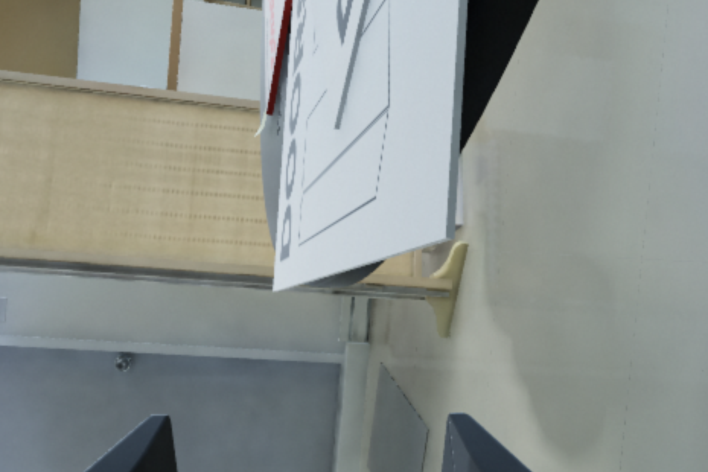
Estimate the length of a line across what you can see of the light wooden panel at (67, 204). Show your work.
Actual span ~ 52.5 cm
Endpoints: (60, 276), (80, 79)
Span in pixels = sqrt((80 - 60)**2 + (276 - 79)**2) = 198 px
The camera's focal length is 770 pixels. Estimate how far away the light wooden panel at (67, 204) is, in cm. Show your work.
Depth = focal length * actual span / span in pixels = 770 * 52.5 / 198 = 204.2 cm
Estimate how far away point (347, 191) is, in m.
0.27
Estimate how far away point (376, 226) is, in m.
0.22
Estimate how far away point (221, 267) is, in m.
2.02
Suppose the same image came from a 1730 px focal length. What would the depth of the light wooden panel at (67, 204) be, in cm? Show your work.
Depth = focal length * actual span / span in pixels = 1730 * 52.5 / 198 = 458.7 cm
